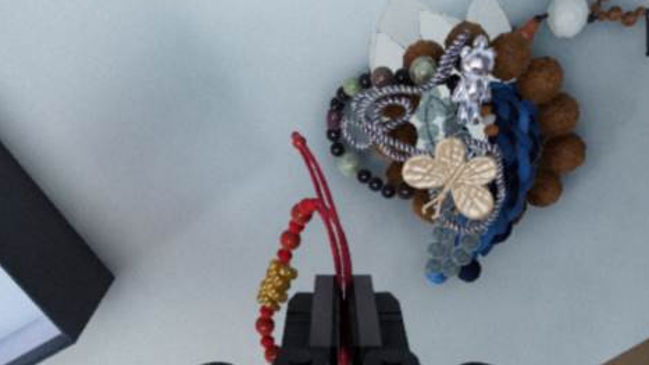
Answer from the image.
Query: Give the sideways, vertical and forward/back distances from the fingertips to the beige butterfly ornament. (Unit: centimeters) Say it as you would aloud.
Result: right four centimetres / up one centimetre / forward ten centimetres
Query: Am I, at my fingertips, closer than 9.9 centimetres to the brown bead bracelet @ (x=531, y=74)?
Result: nope
